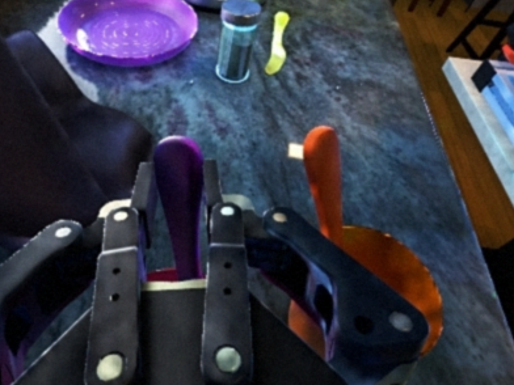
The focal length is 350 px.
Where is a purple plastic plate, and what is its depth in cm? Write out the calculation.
Location: (138, 22)
Edges: (58, 26), (197, 26)
Span in the image = 197 − 58 = 139 px
Physical span ≈ 18.6 cm
Distance = focal length × physical span / span in the image = 350 × 18.6 / 139 = 46.8 cm
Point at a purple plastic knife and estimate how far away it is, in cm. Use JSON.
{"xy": [182, 208], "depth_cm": 17.1}
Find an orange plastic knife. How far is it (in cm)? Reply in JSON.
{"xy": [329, 173], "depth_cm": 19.6}
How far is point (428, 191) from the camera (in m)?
0.359
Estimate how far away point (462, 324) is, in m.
0.275
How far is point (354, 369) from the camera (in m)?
0.088
